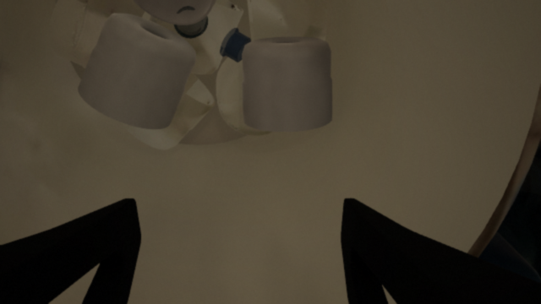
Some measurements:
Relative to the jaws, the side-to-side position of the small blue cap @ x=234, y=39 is 1.7 centimetres left.
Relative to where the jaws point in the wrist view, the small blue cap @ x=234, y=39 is 0.2 centimetres up.
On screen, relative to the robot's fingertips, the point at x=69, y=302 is lower.
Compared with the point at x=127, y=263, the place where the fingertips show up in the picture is higher.
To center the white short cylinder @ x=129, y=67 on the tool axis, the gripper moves 7.2 centimetres left and 0.1 centimetres up.
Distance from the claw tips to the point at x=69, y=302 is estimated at 11.7 centimetres.
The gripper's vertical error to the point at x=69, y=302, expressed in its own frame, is 7.4 centimetres down.
